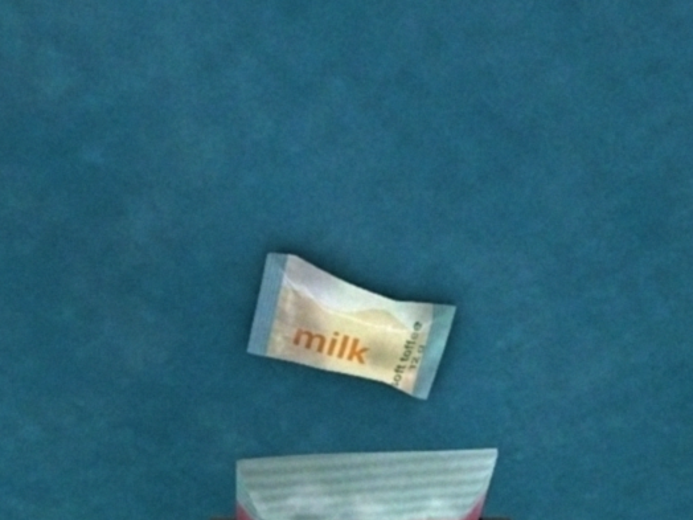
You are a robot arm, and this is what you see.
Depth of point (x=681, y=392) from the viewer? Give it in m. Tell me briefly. From the viewpoint of this photo, point (x=681, y=392) is 0.296 metres away.
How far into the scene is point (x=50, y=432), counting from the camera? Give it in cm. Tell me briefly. The camera sees point (x=50, y=432) at a depth of 31.1 centimetres.
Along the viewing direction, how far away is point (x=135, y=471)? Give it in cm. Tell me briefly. Point (x=135, y=471) has a depth from the camera of 31.8 centimetres.
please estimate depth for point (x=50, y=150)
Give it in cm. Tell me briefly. In camera coordinates, point (x=50, y=150) has a depth of 26.1 centimetres.
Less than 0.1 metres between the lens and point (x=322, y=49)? Nope
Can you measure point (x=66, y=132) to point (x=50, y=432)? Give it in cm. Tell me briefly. Point (x=50, y=432) lies at a distance from point (x=66, y=132) of about 12.9 centimetres.
